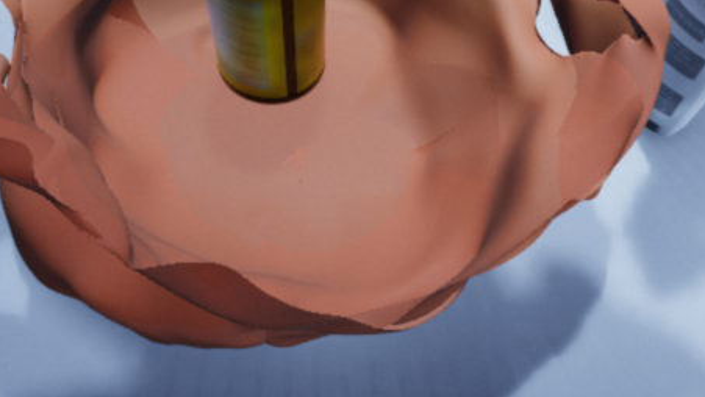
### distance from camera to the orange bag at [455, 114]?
About 30.3 cm

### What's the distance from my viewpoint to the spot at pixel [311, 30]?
About 29.0 cm

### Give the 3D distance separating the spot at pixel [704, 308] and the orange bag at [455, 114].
About 13.8 cm

